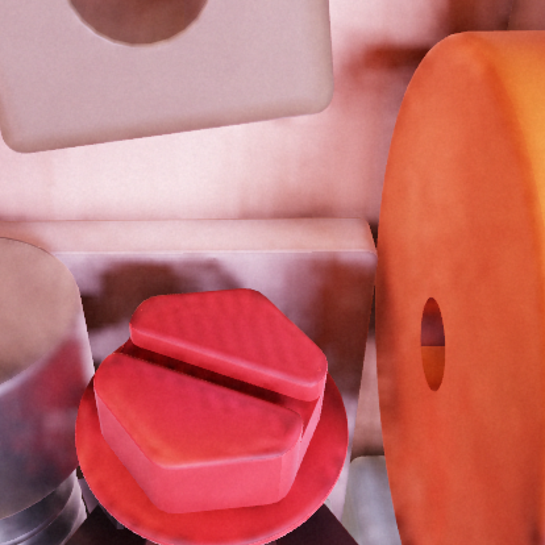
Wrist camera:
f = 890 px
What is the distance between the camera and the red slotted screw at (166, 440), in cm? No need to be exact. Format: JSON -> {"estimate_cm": 10}
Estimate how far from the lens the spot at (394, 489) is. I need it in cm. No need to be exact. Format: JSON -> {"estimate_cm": 13}
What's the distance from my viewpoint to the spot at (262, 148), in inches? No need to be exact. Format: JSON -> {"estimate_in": 5}
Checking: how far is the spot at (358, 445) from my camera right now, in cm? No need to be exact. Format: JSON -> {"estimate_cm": 17}
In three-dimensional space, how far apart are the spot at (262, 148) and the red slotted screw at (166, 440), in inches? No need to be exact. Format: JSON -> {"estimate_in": 2}
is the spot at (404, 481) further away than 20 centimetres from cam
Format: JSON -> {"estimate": false}
